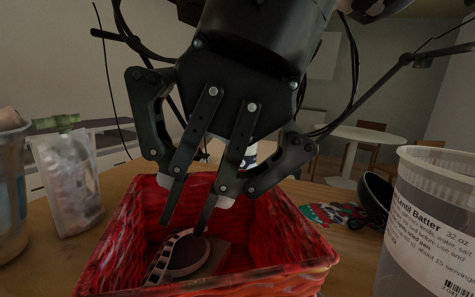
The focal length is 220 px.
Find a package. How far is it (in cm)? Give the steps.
Pixel: (69, 159)
Edge pixels: (57, 134), (86, 229)
Span in pixels = sqrt((86 - 57)^2 + (229 - 134)^2) = 99 px
True span: about 11.1 cm
Distance = focal length * true span / span in pixels = 220 * 11.1 / 99 = 24.7 cm
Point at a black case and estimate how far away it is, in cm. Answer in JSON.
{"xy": [378, 196], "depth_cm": 37.0}
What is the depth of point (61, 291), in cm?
17.7
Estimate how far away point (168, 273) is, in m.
0.176
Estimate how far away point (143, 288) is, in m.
0.095
